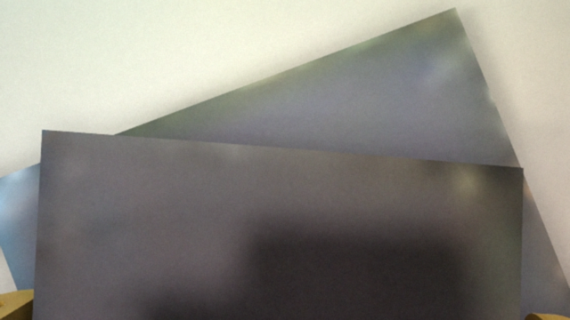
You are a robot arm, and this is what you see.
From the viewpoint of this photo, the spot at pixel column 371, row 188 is 87mm away.
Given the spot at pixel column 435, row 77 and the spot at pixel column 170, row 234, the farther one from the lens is the spot at pixel column 435, row 77.
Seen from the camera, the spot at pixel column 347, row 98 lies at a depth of 107mm.
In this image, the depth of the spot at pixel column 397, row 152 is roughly 107mm.
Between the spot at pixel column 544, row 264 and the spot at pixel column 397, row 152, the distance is 42mm.
